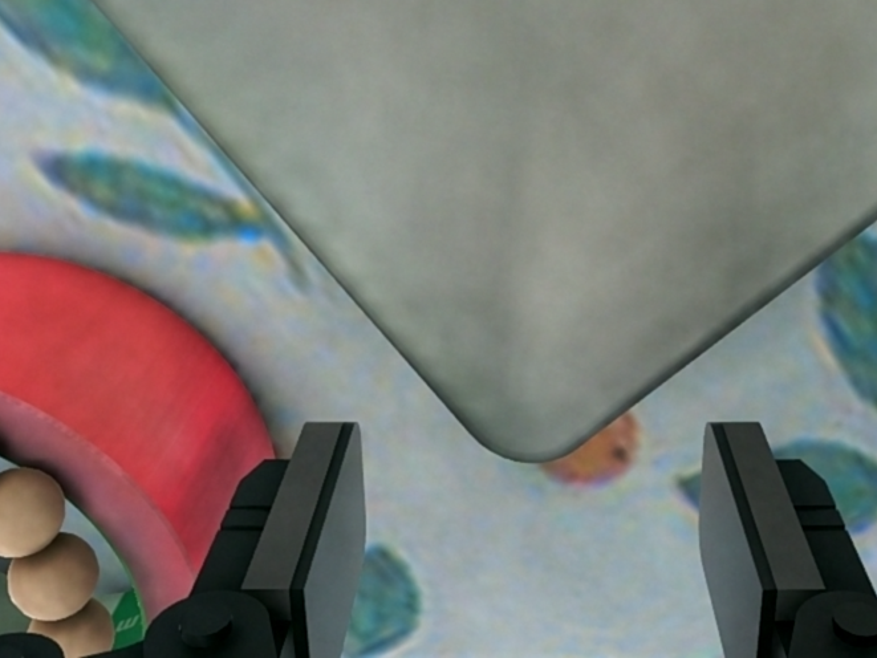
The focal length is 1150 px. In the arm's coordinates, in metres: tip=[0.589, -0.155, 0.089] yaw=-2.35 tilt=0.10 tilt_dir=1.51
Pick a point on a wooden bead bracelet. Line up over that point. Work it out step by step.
Wooden bead bracelet: pixel (37, 568)
Where the gripper would land: (557, 271)
Offset right in the image ~ -0.085 m
Offset up in the image ~ -0.036 m
Image right, in the arm's axes = (cos(yaw), sin(yaw)) = (cos(-2.35), sin(-2.35)) = (-0.703, -0.711)
Image up, in the arm's axes = (-sin(yaw), cos(yaw)) = (0.711, -0.703)
Move = offset right * image right + offset up * image up = -0.085 * (-0.703, -0.711) + (-0.036) * (0.711, -0.703) = (0.034, 0.086) m
New position = tip + move = (0.589, -0.155) + (0.034, 0.086) = (0.623, -0.069) m
Length of the move = sqrt(0.034**2 + 0.086**2) = 0.092 m
Lined up already (within 0.02 m)? 0.092 >= 0.02, so no
